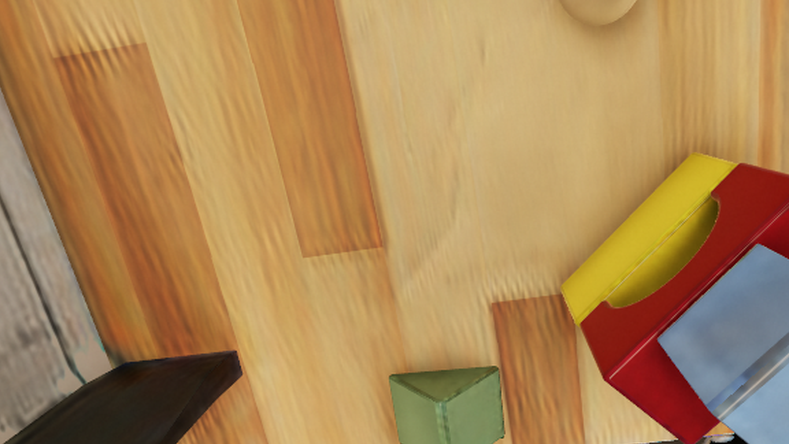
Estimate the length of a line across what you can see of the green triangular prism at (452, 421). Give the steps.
True size: about 3.9 cm
Edge pixels: (397, 426), (503, 417)
Apparent size = sqrt((503 - 397)^2 + (426 - 417)^2) = 106 px
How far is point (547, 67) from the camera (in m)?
0.153
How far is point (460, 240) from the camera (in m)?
0.169
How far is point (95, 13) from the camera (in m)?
0.151
